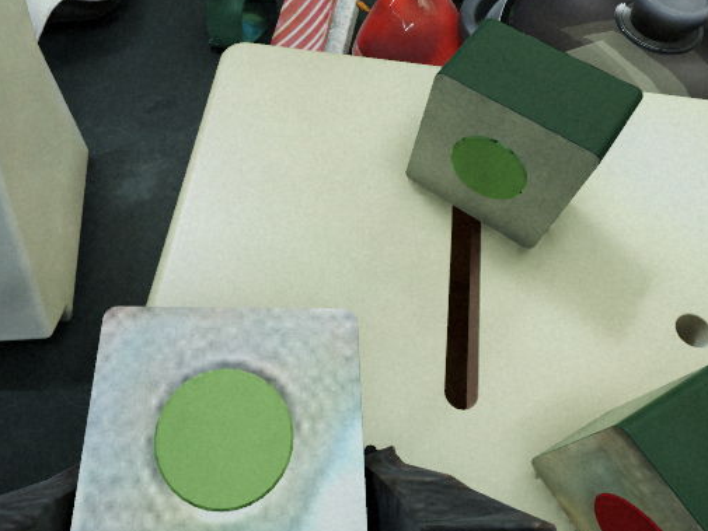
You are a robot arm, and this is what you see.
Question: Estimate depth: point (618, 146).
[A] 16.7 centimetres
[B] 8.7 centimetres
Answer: A

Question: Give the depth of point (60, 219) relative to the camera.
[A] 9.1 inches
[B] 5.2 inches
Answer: A

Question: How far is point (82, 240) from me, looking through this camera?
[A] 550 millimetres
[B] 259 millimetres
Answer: B

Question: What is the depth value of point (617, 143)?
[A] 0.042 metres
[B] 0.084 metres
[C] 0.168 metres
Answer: C

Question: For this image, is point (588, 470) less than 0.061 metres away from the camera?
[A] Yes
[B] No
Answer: B

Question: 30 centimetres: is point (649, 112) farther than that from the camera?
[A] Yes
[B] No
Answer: B

